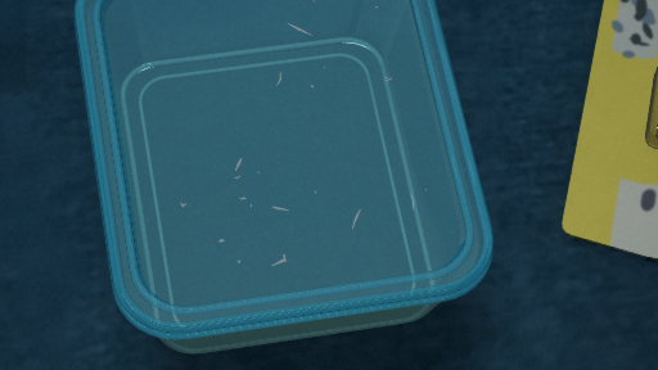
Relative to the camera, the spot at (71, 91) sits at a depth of 68.4 cm.
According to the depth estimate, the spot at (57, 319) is 64.1 cm from the camera.
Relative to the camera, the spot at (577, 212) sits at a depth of 66.9 cm.
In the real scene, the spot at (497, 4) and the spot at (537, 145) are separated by 6.3 cm, point to point.
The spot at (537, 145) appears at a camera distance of 68.4 cm.
